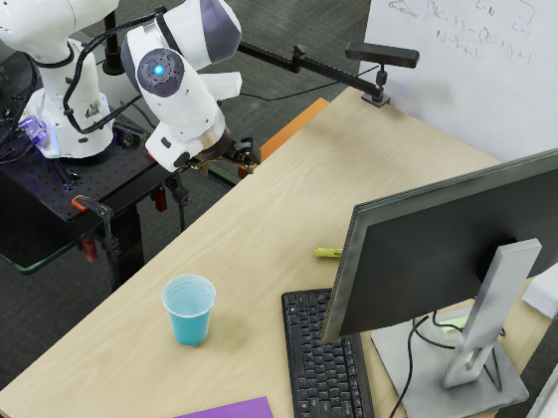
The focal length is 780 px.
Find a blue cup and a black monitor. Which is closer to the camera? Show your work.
Blue cup: at (186, 292), depth ≈ 145.7 cm
Black monitor: at (391, 274), depth ≈ 116.8 cm
Comparison: 116.8 < 145.7
Closer to the camera: black monitor
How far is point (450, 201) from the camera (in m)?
1.112
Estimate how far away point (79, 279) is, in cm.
248.6
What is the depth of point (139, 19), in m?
1.177
